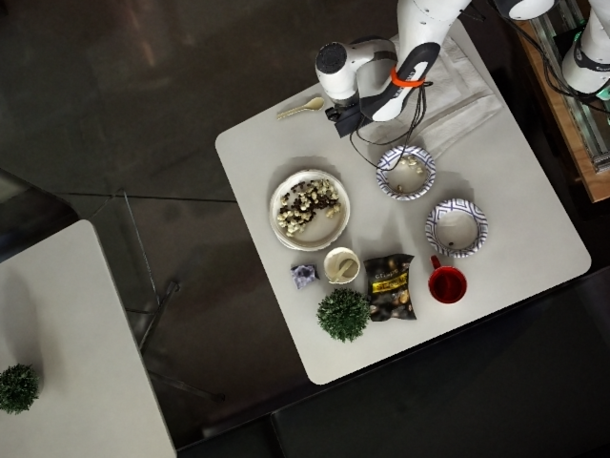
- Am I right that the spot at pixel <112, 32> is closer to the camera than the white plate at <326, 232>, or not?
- No
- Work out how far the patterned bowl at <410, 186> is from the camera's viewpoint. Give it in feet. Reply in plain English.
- It's roughly 5 feet from the lens.
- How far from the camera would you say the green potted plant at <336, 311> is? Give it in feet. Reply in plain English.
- It's roughly 5 feet from the lens.
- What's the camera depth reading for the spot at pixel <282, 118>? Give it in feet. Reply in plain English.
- It's roughly 5 feet from the lens.
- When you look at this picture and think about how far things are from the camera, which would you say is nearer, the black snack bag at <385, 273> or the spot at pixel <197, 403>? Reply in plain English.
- The closer one is the black snack bag at <385, 273>.
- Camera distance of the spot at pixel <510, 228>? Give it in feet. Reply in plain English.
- 5 feet from the camera.
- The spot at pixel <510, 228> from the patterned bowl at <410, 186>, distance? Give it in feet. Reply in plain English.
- approx 1 foot
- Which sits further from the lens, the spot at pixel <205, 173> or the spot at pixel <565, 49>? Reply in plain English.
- The spot at pixel <205, 173> is the more distant one.
